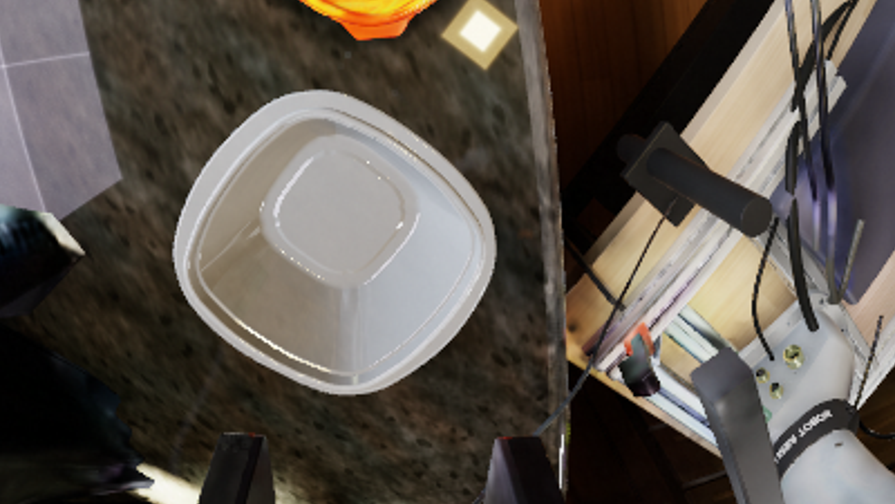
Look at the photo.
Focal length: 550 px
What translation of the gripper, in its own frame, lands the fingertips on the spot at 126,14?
The move is 6.9 inches left, 3.6 inches up and 12.0 inches forward.
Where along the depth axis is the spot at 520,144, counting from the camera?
Roughly 14.8 inches.
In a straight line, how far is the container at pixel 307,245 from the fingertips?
Something like 12.6 inches.
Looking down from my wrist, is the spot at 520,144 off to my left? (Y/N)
N
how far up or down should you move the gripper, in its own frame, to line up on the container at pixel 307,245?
The up/down move of the end effector in its own frame that lines it up with the container at pixel 307,245 is 3.2 inches down.
